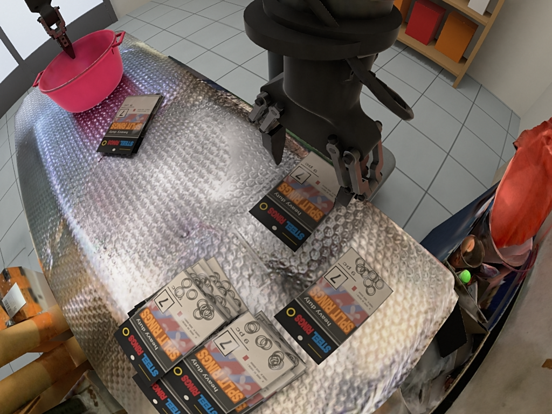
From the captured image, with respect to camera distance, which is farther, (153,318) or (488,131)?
(488,131)

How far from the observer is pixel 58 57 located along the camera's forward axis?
0.34 meters

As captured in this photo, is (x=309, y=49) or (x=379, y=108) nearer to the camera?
(x=309, y=49)

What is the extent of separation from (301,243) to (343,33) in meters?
0.22

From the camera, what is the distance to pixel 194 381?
20.5 cm

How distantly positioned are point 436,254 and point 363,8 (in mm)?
683

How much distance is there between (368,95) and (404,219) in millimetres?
735

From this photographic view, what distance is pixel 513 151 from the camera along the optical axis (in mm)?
1223

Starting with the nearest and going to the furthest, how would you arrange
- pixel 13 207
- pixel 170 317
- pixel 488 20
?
pixel 170 317
pixel 488 20
pixel 13 207

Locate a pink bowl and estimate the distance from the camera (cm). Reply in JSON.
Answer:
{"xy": [98, 59], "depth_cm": 30.5}

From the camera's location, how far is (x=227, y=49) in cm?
153.5

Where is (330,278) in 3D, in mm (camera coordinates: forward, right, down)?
(262, 56, 73)

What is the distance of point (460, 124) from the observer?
1.29 metres

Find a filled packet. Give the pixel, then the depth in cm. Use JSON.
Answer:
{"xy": [196, 378], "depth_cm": 20.6}

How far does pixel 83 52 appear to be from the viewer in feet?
1.23

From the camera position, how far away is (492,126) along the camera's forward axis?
1296 millimetres

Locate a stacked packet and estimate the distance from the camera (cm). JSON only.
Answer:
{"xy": [174, 312], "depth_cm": 23.0}

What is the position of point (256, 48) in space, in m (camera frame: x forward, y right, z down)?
(1.528, -0.128, -1.030)

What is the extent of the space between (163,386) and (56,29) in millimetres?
622

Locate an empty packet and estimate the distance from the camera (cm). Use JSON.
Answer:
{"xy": [122, 125], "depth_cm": 34.1}

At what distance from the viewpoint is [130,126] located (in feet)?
1.11
